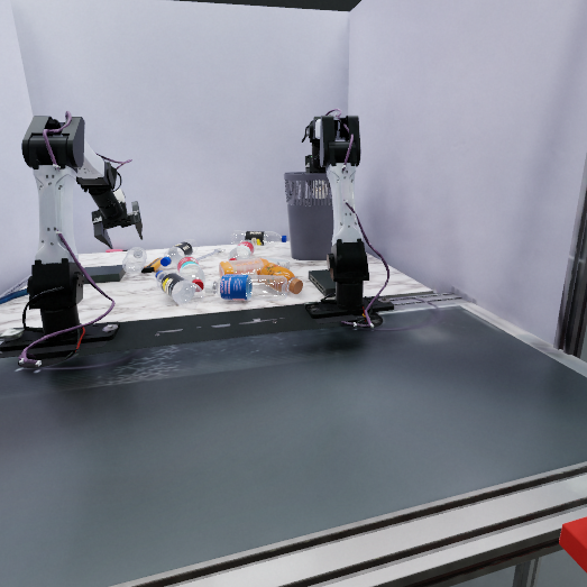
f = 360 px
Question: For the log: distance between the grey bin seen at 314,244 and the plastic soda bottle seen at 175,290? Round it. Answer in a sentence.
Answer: The actual distance between the grey bin seen at 314,244 and the plastic soda bottle seen at 175,290 is close to 0.54 m.

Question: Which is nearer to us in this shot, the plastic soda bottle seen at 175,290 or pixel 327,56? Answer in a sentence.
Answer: Checking the plastic soda bottle seen at 175,290 against pixel 327,56, the one with less depth is the plastic soda bottle seen at 175,290.

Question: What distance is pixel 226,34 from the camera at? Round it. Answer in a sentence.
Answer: From the lens, pixel 226,34 is about 1.24 m away.

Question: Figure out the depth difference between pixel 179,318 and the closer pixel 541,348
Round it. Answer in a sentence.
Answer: Seen from the camera, pixel 179,318 lies further off than pixel 541,348 by about 0.13 m.

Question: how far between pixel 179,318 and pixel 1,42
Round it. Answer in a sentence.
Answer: The Euclidean distance from pixel 179,318 to pixel 1,42 measures 1.10 m.

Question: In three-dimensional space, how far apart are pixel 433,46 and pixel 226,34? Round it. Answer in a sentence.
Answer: The straight-line distance between pixel 433,46 and pixel 226,34 is 0.80 m.

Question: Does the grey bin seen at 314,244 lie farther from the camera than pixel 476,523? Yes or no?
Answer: Yes.

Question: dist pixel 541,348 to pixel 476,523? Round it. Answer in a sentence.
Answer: The real-world distance between pixel 541,348 and pixel 476,523 is approximately 0.43 m.

